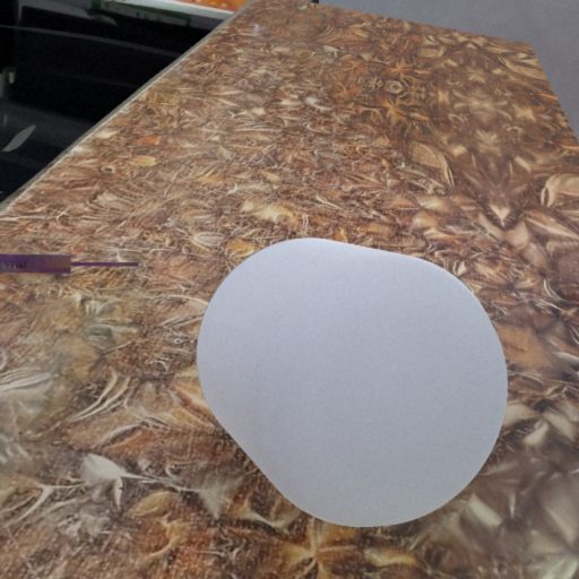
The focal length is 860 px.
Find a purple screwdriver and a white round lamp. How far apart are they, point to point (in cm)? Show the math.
Purple screwdriver: at (59, 261), depth ≈ 62.9 cm
White round lamp: at (304, 381), depth ≈ 35.5 cm
Offset in the image plane ≈ 18.4 cm
Depth offset = 62.9 - 35.5 = 27.4 cm
Distance = √(offset in the image plane² + depth offset²) = √(18.4² + 27.4²) = 33.0 cm
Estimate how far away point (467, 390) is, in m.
0.377
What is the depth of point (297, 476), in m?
0.365
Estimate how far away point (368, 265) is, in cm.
37.2
